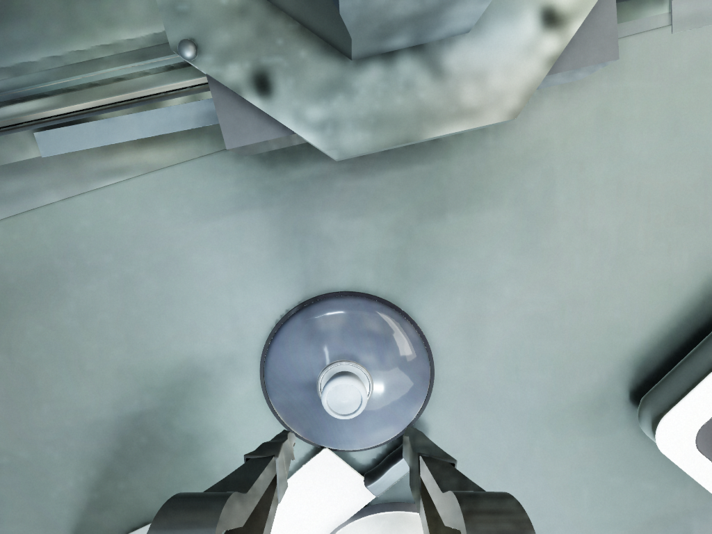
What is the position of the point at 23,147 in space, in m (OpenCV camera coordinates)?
(-0.198, -0.072, 0.203)

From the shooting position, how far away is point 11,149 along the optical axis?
203mm

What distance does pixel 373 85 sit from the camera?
151mm

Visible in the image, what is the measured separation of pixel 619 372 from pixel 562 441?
6.2cm

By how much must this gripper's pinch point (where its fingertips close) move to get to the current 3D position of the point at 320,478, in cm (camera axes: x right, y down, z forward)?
(-2.1, 6.1, 7.0)

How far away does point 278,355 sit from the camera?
0.218 m

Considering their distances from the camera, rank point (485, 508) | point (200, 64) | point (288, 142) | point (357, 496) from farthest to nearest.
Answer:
point (357, 496), point (288, 142), point (200, 64), point (485, 508)

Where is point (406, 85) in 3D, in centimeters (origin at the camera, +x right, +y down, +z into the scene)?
(2.3, -8.1, 15.2)

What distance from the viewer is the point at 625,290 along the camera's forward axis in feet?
0.715

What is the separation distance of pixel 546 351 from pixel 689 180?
133mm

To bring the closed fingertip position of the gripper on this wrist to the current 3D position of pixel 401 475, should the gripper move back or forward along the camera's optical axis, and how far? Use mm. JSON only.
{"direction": "forward", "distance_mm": 60}

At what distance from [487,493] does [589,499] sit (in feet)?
0.735

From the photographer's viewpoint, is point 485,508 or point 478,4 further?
point 478,4

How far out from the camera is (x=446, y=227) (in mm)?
210

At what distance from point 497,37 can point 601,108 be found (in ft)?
0.309

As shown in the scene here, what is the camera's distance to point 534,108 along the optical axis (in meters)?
0.196

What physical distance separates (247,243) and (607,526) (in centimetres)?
33.3

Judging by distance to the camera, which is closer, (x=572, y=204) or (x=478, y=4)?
(x=478, y=4)

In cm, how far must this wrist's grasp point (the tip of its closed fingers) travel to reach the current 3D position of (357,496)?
10.4

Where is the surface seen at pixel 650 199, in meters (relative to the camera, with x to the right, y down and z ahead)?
(0.179, -0.041, 0.206)

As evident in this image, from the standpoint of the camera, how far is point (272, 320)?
0.731 ft

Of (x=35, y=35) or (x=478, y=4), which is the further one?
(x=35, y=35)

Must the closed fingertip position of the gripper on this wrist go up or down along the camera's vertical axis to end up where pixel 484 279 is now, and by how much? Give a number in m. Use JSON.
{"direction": "up", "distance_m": 0.079}

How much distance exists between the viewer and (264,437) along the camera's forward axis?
9.45 inches

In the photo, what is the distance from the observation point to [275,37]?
0.147 meters

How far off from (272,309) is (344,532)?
0.550 ft

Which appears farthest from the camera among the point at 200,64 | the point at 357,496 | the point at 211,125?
the point at 357,496
